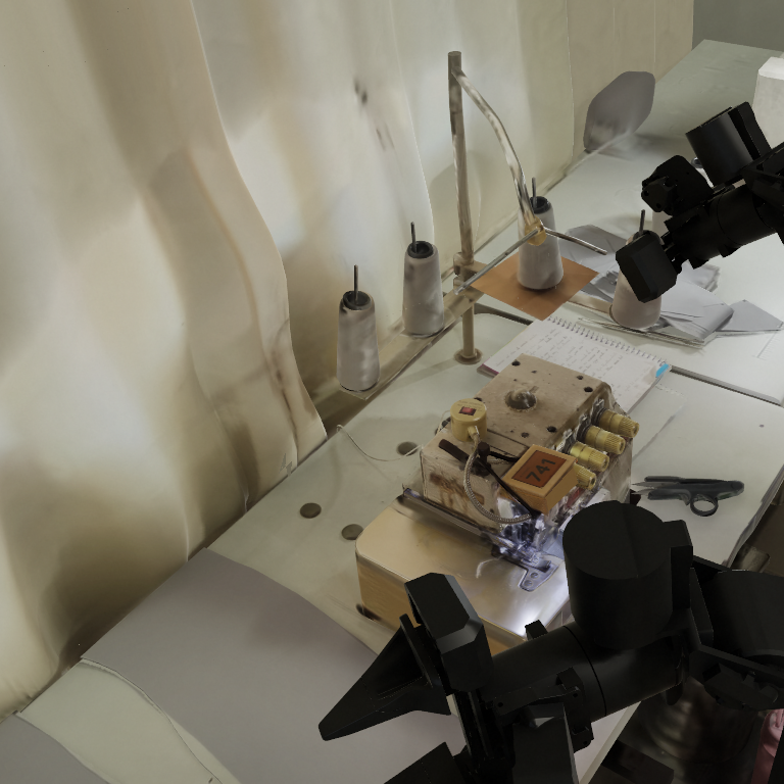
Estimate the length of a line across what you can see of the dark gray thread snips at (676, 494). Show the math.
Physical size ≈ 10.3 cm
Endpoints: (634, 492), (725, 498)
Apparent size = √((725 − 634)² + (498 − 492)²) = 91 px
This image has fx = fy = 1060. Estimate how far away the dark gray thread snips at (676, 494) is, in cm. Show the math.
Distance from the camera = focal length × physical size ÷ apparent size = 1060 × 10.3 ÷ 91 = 120.0 cm
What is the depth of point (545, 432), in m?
1.045
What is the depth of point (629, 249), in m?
1.086
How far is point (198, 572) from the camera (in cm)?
121.6
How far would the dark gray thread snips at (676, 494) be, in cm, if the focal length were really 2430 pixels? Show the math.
Distance from the camera = focal length × physical size ÷ apparent size = 2430 × 10.3 ÷ 91 = 275.0 cm
